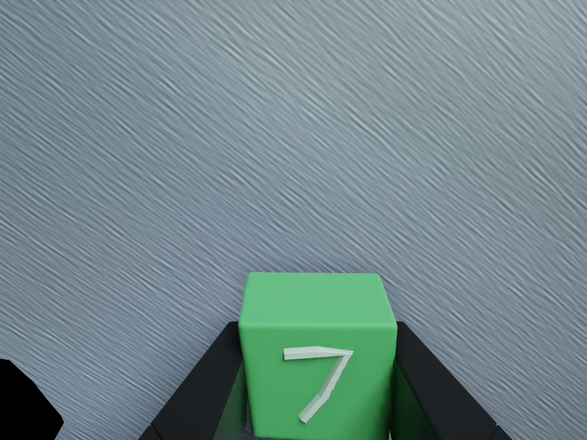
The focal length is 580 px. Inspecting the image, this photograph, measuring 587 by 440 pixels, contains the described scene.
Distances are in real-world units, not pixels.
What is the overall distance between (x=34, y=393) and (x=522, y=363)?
0.173 meters

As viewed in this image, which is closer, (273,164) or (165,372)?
(273,164)

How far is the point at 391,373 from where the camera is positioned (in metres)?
0.110

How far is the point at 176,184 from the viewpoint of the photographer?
0.149 m

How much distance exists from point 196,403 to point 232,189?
0.066 metres

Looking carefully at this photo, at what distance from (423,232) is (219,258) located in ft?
0.182

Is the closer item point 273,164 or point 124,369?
point 273,164

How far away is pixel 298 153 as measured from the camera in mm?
147

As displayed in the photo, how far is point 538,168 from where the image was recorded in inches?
5.83

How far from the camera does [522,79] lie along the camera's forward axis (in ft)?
0.461

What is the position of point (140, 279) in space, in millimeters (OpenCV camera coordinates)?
(-42, 17, 158)

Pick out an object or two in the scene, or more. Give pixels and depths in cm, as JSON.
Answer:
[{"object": "small green cube", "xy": [319, 331], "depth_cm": 10.7}]

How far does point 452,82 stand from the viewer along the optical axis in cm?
14.1

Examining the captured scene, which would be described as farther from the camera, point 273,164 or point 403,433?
point 273,164

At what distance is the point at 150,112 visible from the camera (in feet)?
0.470

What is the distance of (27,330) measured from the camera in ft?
0.537

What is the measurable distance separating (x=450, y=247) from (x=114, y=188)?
0.090 metres

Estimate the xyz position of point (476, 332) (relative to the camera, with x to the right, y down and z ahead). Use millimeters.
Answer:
(52, 32, 164)
